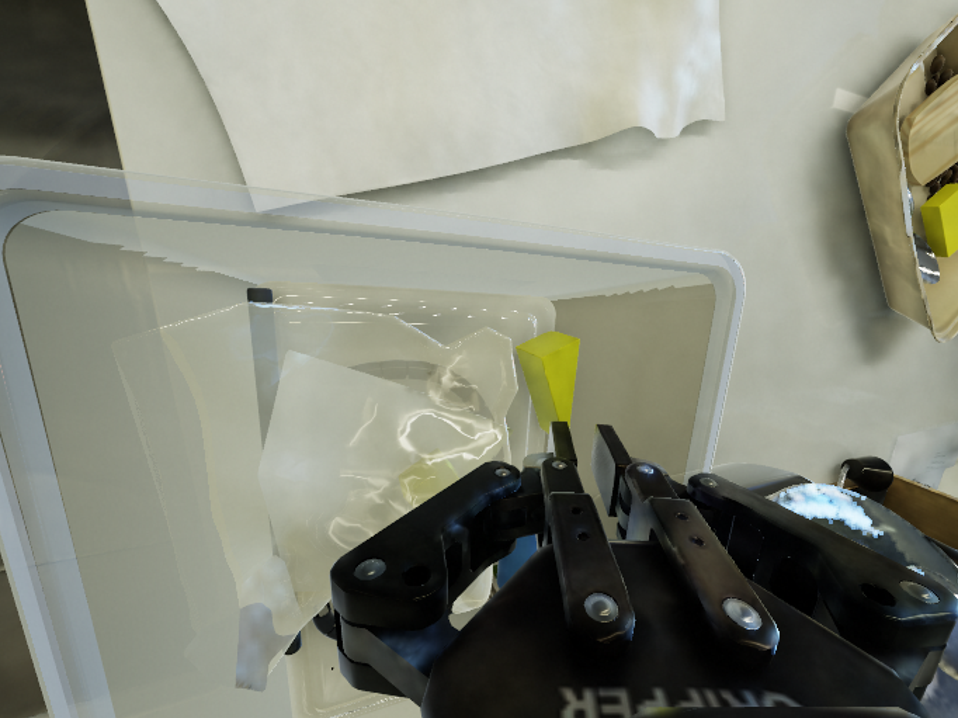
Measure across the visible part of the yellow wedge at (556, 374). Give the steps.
Physical size ~ 5.2 cm
Edge pixels: (544, 333), (570, 417)
Size in the image = sqrt((570 - 544)**2 + (417 - 333)**2) = 88 px
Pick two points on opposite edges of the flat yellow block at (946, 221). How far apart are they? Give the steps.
Physical size ~ 6.2 cm
Edge pixels: (942, 187), (951, 254)
Size in the image = sqrt((951 - 942)**2 + (254 - 187)**2) = 68 px
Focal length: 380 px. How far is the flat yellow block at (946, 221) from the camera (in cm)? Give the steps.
Depth = focal length * physical size / size in the image = 380 * 6.2 / 68 = 34.6 cm
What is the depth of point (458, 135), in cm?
18.2
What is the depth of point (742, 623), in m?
0.065
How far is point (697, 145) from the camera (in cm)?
24.4
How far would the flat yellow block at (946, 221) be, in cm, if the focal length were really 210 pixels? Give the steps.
Depth = focal length * physical size / size in the image = 210 * 6.2 / 68 = 19.1 cm
